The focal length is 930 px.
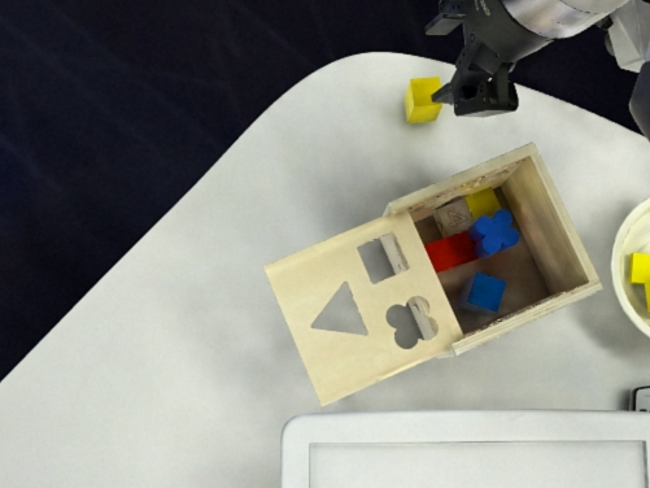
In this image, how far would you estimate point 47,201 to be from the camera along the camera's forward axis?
1690mm

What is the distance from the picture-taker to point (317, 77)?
0.95 meters

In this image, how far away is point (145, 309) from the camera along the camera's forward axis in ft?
3.01

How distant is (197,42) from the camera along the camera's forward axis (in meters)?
1.74

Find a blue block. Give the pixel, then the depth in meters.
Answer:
(485, 296), 0.850 meters

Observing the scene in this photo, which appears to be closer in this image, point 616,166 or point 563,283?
point 563,283

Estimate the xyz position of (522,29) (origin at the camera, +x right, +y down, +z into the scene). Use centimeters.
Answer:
(13.8, -15.0, 64.0)

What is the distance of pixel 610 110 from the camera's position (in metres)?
1.73

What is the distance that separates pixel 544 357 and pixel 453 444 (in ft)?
0.58

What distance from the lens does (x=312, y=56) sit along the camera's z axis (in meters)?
1.74

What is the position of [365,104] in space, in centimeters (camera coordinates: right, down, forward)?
(4.1, -14.3, 95.0)

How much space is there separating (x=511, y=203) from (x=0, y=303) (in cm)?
107.0

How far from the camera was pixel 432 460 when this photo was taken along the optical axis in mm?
787

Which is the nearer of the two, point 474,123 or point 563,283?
point 563,283

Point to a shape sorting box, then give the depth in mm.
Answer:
(550, 274), 883 mm

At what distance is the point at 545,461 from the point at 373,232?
9.53 inches

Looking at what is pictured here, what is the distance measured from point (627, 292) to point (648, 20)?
0.34m

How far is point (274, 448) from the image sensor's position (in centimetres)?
90.0
